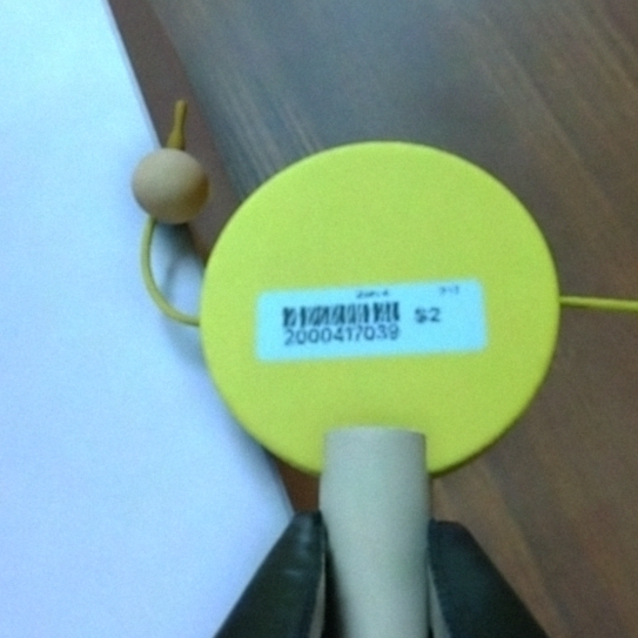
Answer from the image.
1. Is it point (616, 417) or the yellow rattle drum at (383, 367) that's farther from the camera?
point (616, 417)
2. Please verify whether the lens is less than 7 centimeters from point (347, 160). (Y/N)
N
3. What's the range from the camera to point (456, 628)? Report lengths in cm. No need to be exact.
7 centimeters
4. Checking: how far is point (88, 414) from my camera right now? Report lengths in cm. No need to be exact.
12 centimeters
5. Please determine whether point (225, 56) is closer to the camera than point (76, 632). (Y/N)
N
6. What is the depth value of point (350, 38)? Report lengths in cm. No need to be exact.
24 centimeters
